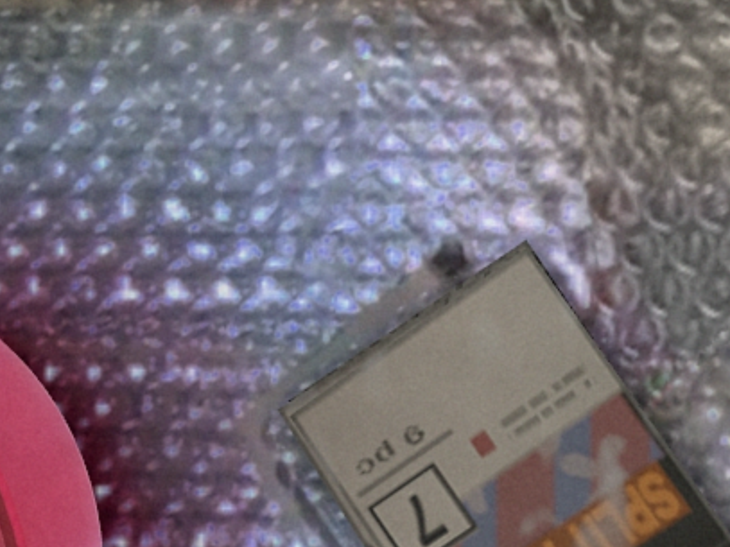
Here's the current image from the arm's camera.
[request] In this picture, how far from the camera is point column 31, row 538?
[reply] 11.5 inches
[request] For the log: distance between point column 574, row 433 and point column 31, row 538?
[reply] 4.7 inches
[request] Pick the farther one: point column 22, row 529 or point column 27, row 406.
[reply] Point column 27, row 406
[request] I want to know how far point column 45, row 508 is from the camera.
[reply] 12.0 inches
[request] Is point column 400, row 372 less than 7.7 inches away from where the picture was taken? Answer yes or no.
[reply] No
